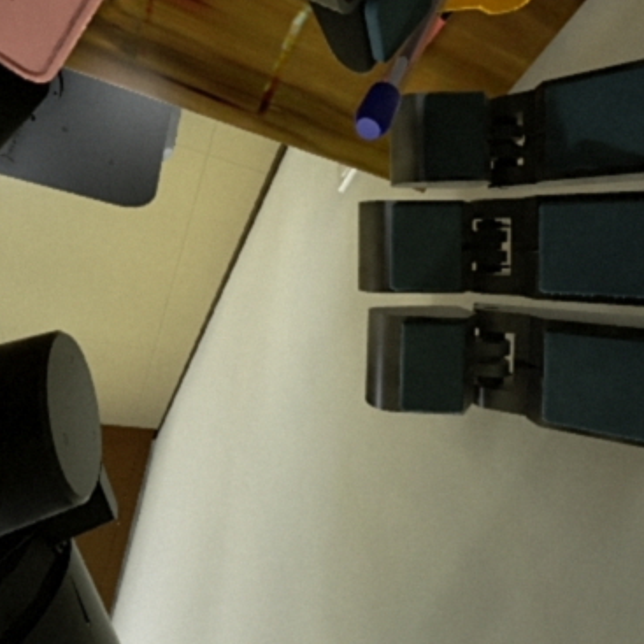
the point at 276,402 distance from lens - 739 mm
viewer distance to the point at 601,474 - 207 mm
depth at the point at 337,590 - 427 mm
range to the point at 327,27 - 84 mm
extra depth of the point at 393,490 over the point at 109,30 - 112 mm
